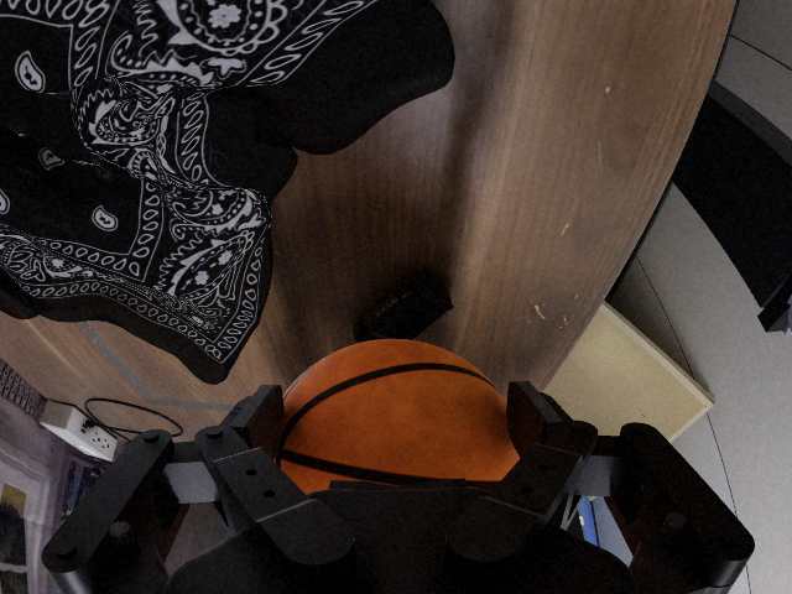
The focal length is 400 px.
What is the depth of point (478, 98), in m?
0.165
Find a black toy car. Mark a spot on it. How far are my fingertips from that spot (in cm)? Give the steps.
Where the fingertips would meet: at (395, 402), depth ≈ 14.9 cm
Black toy car: at (408, 308), depth ≈ 25.1 cm
Ahead = object depth - fingertip depth = 25.1 - 14.9 = 10.2 cm
Right of the fingertips ≈ 0.8 cm
Down from the fingertips ≈ -3.3 cm
Distance = √(ahead² + right² + down²) = √(10.2² + 0.8² + (-3.3)²) = 10.8 cm
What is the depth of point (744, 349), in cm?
77.6
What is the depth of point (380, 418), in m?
0.123
